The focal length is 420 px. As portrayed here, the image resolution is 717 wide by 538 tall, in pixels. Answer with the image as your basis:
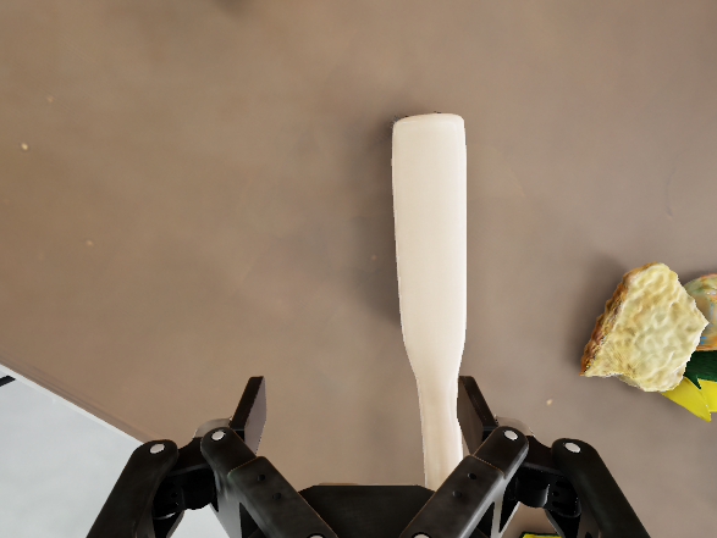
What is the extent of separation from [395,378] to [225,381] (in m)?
0.12

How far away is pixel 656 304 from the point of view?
0.850 feet

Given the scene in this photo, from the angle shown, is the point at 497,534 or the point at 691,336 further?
the point at 691,336

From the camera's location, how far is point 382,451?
1.059ft

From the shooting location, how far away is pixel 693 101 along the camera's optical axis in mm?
257

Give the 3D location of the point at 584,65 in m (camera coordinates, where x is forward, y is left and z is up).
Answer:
(0.250, -0.136, 0.123)

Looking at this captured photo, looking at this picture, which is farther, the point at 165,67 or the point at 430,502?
the point at 165,67

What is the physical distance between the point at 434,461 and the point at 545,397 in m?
0.12

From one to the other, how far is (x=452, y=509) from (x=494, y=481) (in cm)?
1.7

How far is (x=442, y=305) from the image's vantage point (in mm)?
236

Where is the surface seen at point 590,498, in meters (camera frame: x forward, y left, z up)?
(0.119, -0.065, -0.064)

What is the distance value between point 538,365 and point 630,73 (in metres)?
0.20

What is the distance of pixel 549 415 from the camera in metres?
0.32

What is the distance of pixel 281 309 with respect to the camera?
0.29m

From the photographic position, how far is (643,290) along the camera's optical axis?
25.9 centimetres

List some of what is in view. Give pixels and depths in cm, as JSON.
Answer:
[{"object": "beige brush", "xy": [425, 153], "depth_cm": 21.1}, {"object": "cream irregular chunk", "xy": [647, 308], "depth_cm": 26.1}]

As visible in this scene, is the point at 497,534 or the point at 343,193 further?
the point at 343,193

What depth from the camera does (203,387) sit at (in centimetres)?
30.6
